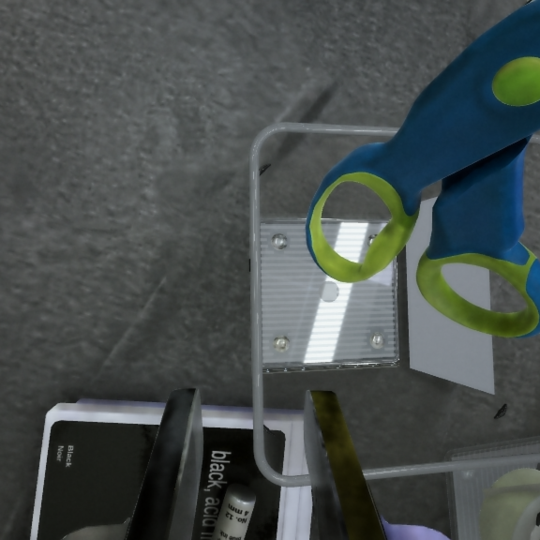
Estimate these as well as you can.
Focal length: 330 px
If I wanted my jaws lined up with the spot at pixel x=305, y=508, how far would I slide sideways?
A) left: 25 mm
B) right: 25 mm
Answer: B
Robot: what's my move to the spot at pixel x=5, y=452 in my own frame, on all axes?
A) left: 112 mm / up: 70 mm / forward: 48 mm
B) right: 112 mm / up: 70 mm / forward: 48 mm
C) left: 112 mm / down: 70 mm / forward: 48 mm
D) right: 112 mm / down: 70 mm / forward: 48 mm
Answer: C
In the wrist view, how should the gripper be shifted to sit in line with the spot at pixel x=170, y=210?
A) right: 40 mm / down: 29 mm
B) left: 40 mm / up: 29 mm
C) right: 40 mm / up: 29 mm
D) left: 40 mm / down: 29 mm
Answer: B
distance from camera to the spot at pixel x=305, y=508?
A) 324 mm
B) 676 mm
C) 155 mm
D) 1412 mm
Answer: C
Give the vertical distance between the gripper's pointing direction and the spot at pixel x=305, y=508 in the hand-mounted camera view.
A) up: 97 mm
B) down: 97 mm
Answer: B
how much further does the gripper need to advance to be level with the spot at pixel x=170, y=210
A) 229 mm
B) 70 mm
C) 104 mm
D) 154 mm
Answer: C
